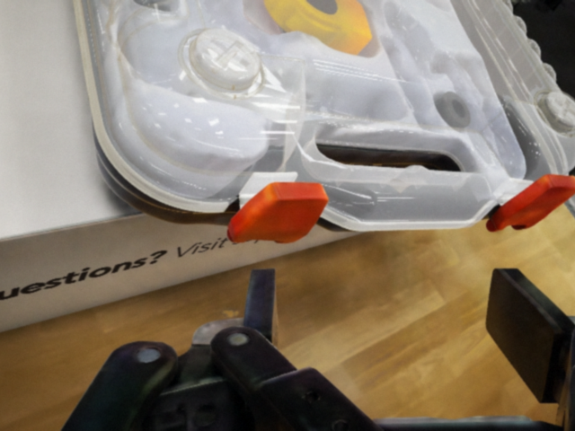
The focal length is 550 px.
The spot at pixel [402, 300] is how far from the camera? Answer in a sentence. It's about 45.2 cm away.
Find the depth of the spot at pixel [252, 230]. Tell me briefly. About 21.2 cm from the camera.
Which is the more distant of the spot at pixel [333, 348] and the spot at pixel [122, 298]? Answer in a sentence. The spot at pixel [333, 348] is further away.
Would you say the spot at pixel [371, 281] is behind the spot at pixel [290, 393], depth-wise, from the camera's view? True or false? true
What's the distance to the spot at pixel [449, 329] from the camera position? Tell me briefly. 45.9 cm or so.
